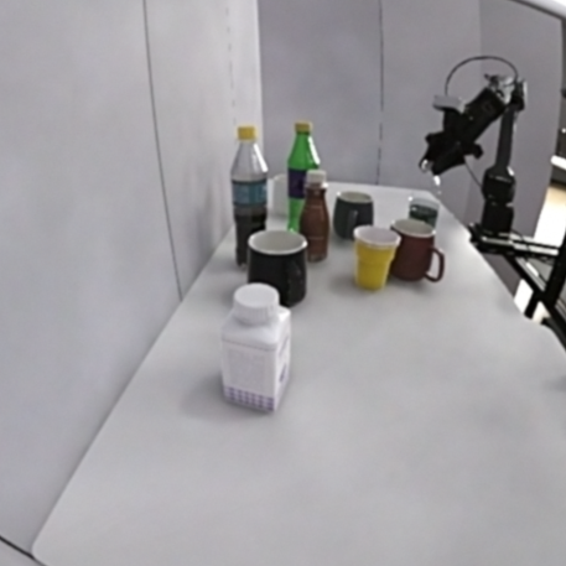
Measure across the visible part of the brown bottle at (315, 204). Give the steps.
Real size ≈ 16.3 cm
Edge pixels: (311, 262), (319, 169)
Apparent size = sqrt((319 - 311)^2 + (262 - 169)^2) = 93 px
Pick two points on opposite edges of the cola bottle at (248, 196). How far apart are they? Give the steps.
Real size ≈ 5.7 cm
Edge pixels: (231, 196), (267, 196)
Apparent size = 267 - 231 = 36 px
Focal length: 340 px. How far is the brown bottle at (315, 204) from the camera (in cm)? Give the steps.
Distance from the camera = focal length * real size / apparent size = 340 * 16.3 / 93 = 59.6 cm
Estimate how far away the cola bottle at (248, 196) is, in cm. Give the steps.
Distance from the camera = focal length * real size / apparent size = 340 * 5.7 / 36 = 53.8 cm
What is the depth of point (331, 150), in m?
1.077
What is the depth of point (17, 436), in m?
0.206
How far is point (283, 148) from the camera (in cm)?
111.3
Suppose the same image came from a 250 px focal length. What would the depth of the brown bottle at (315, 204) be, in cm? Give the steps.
Distance from the camera = focal length * real size / apparent size = 250 * 16.3 / 93 = 43.8 cm
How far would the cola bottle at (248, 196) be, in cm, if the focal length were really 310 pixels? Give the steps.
Distance from the camera = focal length * real size / apparent size = 310 * 5.7 / 36 = 49.1 cm
